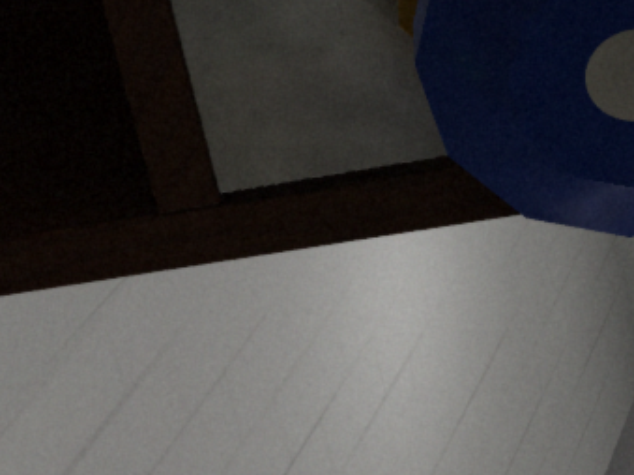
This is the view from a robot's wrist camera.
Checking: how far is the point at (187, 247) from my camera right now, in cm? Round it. 22cm
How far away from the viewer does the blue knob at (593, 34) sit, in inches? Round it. 6in
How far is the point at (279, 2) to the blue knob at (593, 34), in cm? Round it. 5cm
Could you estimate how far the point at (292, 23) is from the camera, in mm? 203mm
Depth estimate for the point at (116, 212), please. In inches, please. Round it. 9in
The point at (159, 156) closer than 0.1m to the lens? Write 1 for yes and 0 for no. 0
